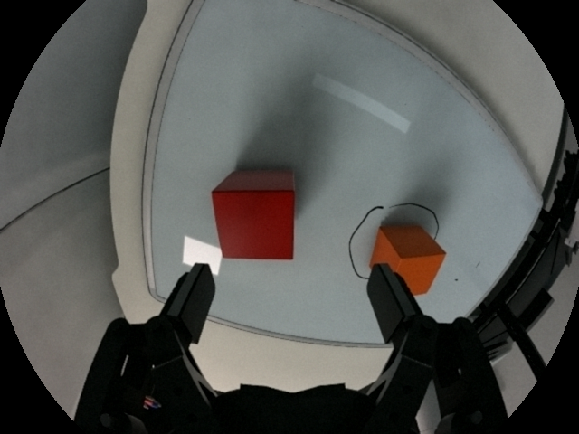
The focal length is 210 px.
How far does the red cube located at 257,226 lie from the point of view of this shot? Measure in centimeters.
About 12.5 cm.
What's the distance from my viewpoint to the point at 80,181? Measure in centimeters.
Approximately 18.7 cm.
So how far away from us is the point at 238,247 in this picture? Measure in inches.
Roughly 5.2 in.
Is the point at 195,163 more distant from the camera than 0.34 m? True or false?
False.
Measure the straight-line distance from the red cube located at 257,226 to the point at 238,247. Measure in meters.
About 0.021 m apart.
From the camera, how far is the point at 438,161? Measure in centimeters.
That's 15.3 cm.
